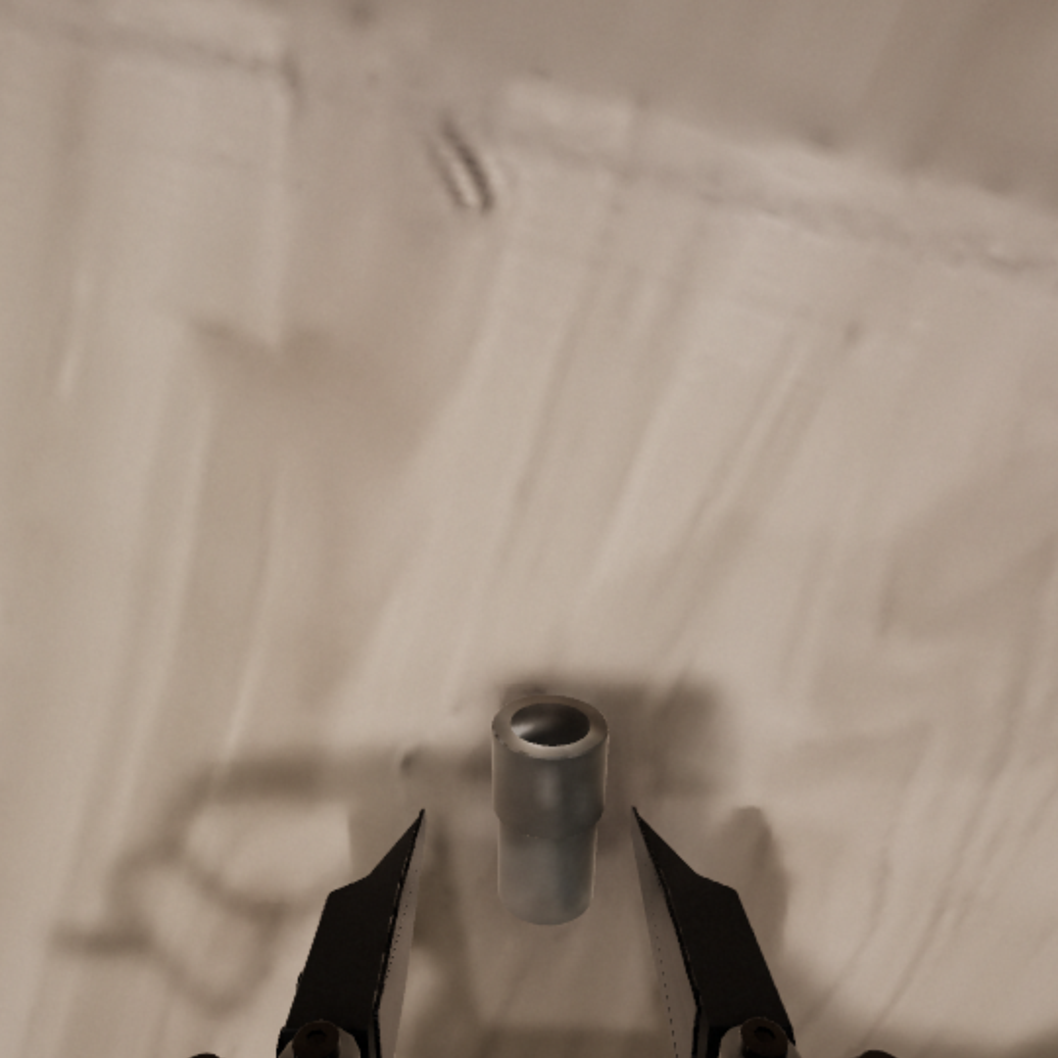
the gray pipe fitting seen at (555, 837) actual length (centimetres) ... 4.6
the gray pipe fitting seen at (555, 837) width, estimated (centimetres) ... 2.1
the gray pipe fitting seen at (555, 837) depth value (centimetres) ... 14.6
